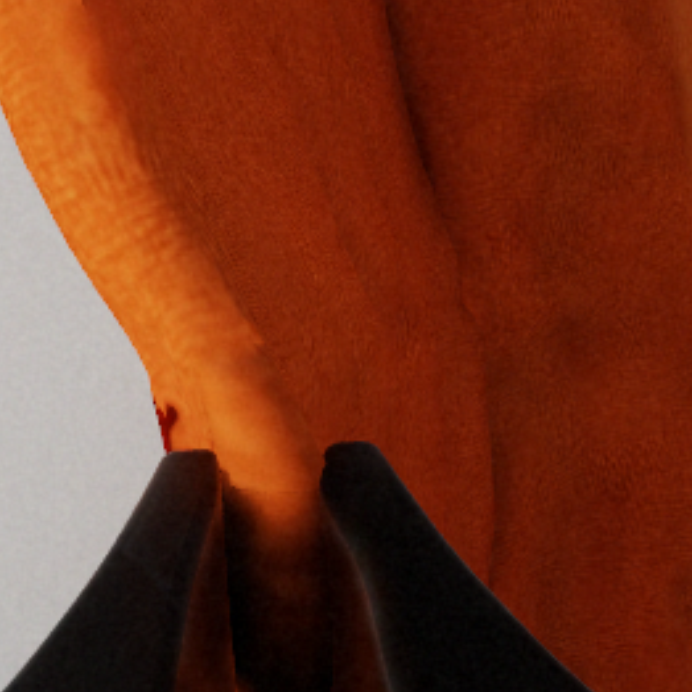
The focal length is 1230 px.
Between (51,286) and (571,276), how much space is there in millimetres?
140

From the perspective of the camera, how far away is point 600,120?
302mm

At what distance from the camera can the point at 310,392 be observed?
16.3 centimetres

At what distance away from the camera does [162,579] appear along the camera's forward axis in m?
0.093

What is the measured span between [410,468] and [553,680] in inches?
6.05

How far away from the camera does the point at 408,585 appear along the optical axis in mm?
91

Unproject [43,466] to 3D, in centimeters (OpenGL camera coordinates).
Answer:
(-8.5, -3.4, -34.4)

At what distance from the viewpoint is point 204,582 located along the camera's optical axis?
0.100m

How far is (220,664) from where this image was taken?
108 mm

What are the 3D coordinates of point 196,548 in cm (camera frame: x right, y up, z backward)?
(-1.2, -1.6, -9.8)

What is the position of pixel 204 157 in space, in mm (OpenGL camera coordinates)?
(-17, 23, -146)

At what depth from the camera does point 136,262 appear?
4.83 inches

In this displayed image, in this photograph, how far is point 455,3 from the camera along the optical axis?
28.6 cm

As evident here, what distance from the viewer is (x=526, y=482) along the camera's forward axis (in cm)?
30.3
